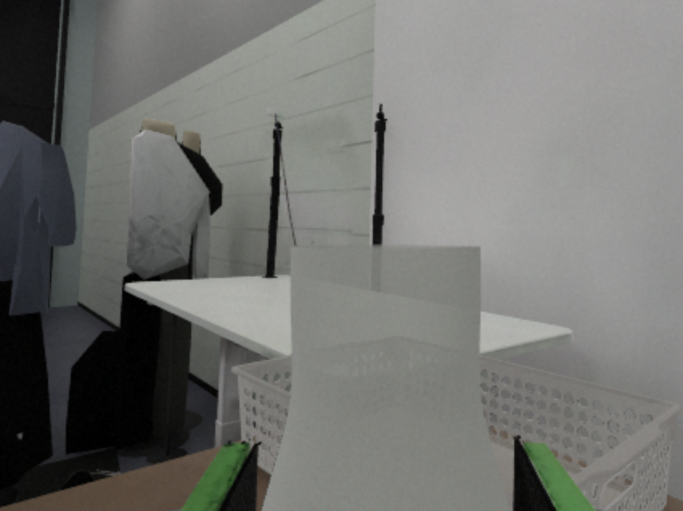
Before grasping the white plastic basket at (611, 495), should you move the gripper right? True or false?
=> True
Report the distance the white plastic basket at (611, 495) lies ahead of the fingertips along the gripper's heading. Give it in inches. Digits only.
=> 9.9
